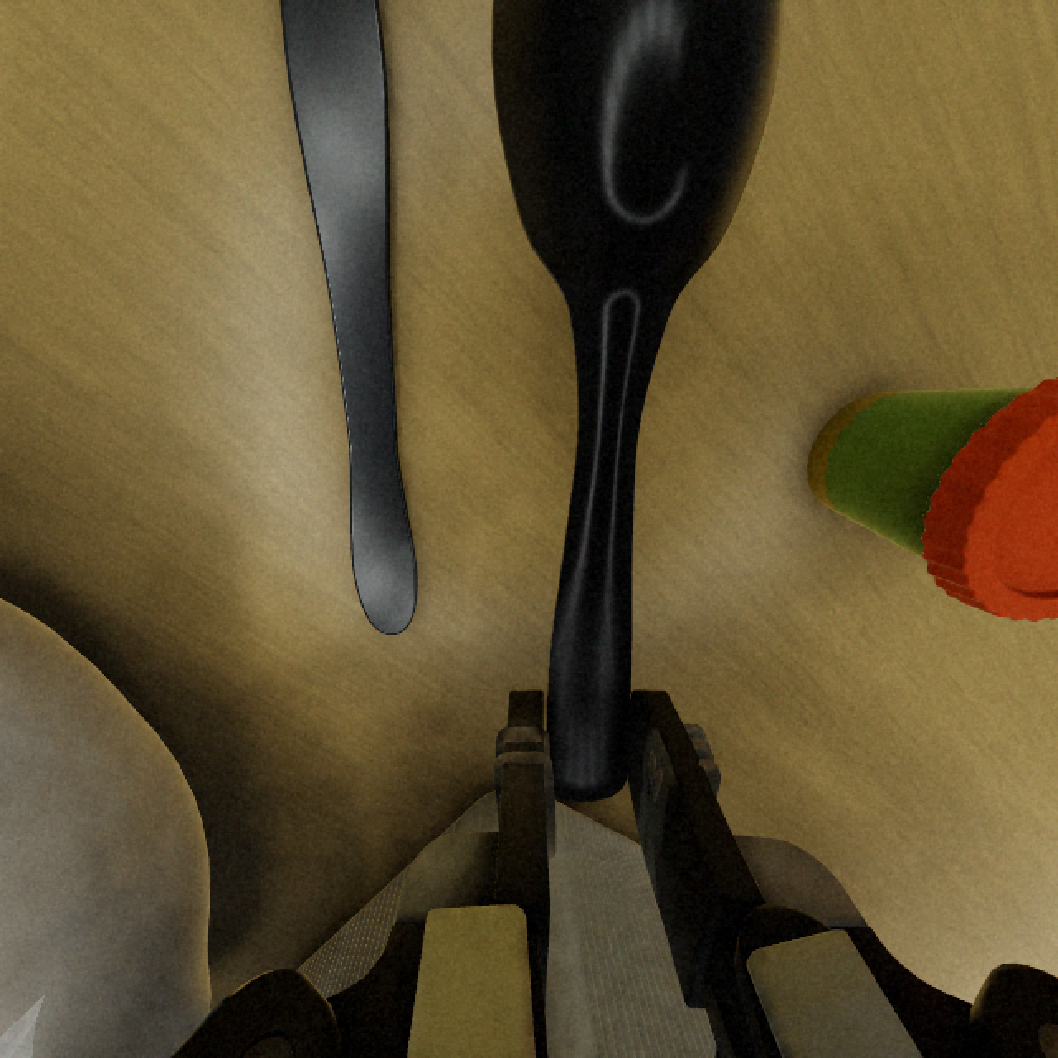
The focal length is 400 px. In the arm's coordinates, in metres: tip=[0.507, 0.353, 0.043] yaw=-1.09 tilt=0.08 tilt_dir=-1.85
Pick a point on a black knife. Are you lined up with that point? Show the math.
Black knife: at (347, 103)
Spot straight below the gripper: (555, 592)
Offset right in the image ≈ -0.048 m
Offset up in the image ≈ 0.124 m
Image right, in the arm's axes = (cos(yaw), sin(yaw)) = (cos(-1.09), sin(-1.09)) = (0.462, -0.887)
Image up, in the arm's axes = (-sin(yaw), cos(yaw)) = (0.887, 0.462)
Move = offset right × image right + offset up × image up = -0.048 × (0.462, -0.887) + 0.124 × (0.887, 0.462) = (0.088, 0.100) m
Target = tip + move = (0.507, 0.353) + (0.088, 0.100) = (0.595, 0.453) m
Length of the move = √(0.088² + 0.100²) = 0.133 m
Lined up (within 0.02 m)? 0.133 ≥ 0.02, so no
